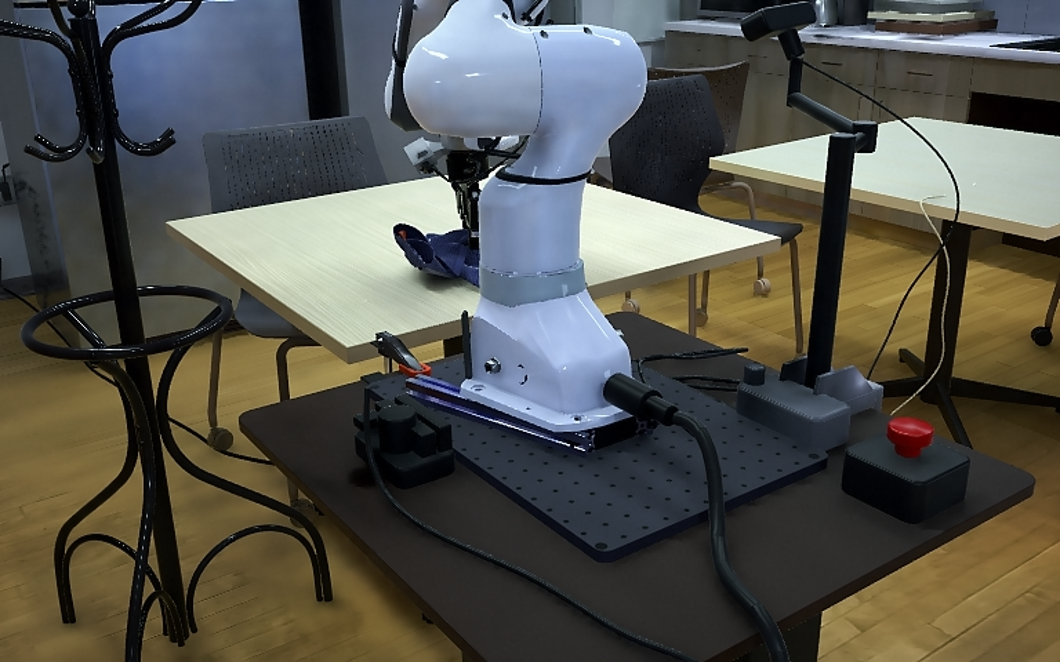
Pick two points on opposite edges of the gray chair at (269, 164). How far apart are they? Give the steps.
Actual span ~ 42.5 cm
Opposite edges: (208, 172), (376, 151)
Span in pixels = sqrt((376 - 208)**2 + (172 - 151)**2) = 169 px
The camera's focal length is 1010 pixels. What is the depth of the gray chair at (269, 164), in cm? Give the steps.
Depth = focal length * actual span / span in pixels = 1010 * 42.5 / 169 = 254.0 cm
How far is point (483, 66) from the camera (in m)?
0.989
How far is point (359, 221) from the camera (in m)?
2.136
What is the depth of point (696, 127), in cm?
308.8
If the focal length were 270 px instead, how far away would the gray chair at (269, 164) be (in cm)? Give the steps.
Depth = focal length * actual span / span in pixels = 270 * 42.5 / 169 = 67.9 cm
